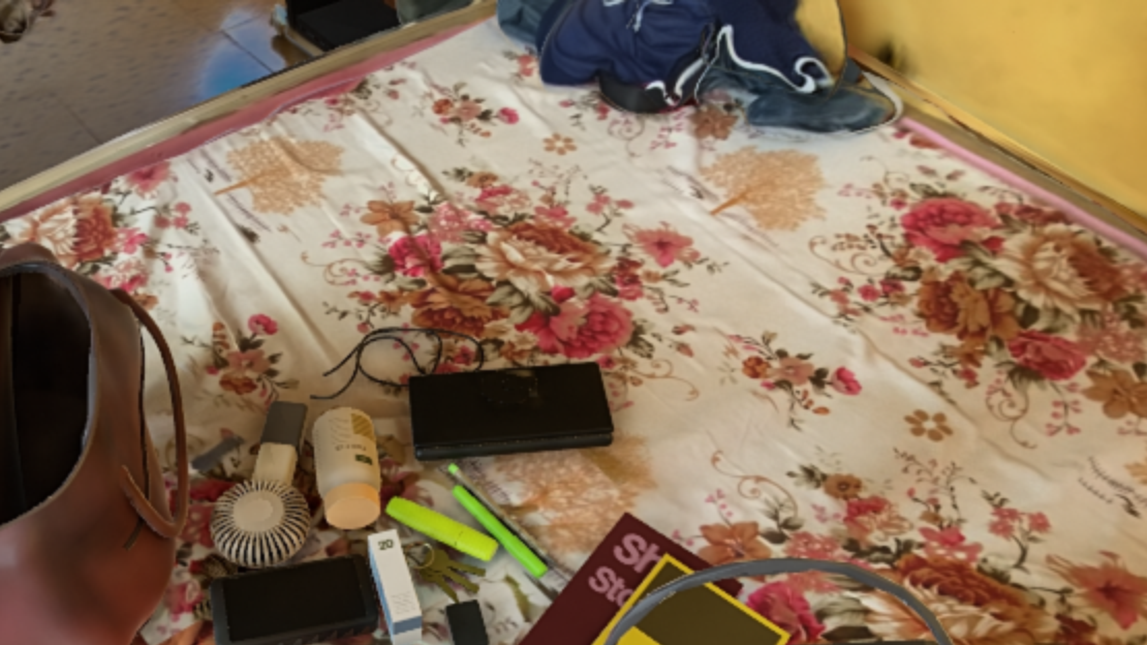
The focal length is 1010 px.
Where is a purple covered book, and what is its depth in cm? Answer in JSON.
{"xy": [618, 581], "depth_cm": 85.0}
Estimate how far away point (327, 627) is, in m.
0.813
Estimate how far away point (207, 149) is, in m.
1.258
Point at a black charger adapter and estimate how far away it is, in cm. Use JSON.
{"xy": [466, 629], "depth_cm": 82.6}
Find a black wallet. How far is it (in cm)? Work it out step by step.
Location: (548, 393)
Endpoints: (411, 419), (609, 403)
Apparent size = √((609 - 411)² + (419 - 403)²) = 199 px
True size ≈ 19.1 cm
Depth = focal length × true size / apparent size = 1010 × 19.1 / 199 = 96.9 cm
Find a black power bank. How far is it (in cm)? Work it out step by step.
Location: (273, 604)
Endpoints: (212, 621), (373, 590)
Apparent size = √((373 - 212)² + (621 - 590)²) = 164 px
True size ≈ 13.1 cm
Depth = focal length × true size / apparent size = 1010 × 13.1 / 164 = 80.7 cm
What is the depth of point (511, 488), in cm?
93.7
